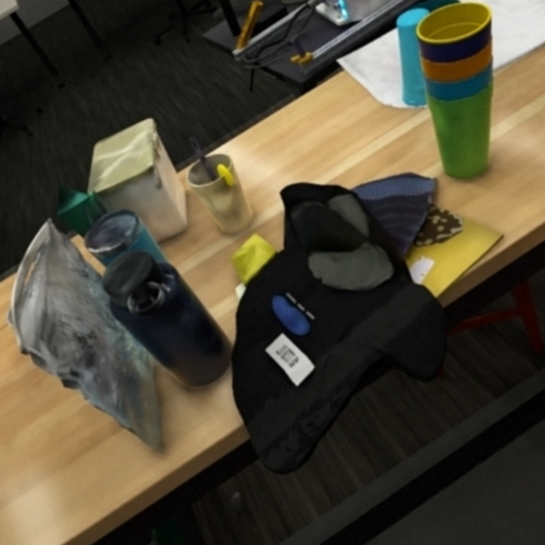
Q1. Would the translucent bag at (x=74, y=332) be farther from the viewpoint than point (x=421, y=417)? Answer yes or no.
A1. No.

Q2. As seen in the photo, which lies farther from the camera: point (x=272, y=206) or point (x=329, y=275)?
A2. Point (x=272, y=206).

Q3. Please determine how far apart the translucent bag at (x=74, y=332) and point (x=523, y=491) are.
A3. About 1326 millimetres.

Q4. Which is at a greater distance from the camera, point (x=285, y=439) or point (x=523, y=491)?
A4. Point (x=523, y=491).

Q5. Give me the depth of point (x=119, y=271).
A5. About 585 millimetres.

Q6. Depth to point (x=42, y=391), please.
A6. About 797 millimetres.

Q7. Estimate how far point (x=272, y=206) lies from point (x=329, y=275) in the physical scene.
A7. About 254 millimetres.

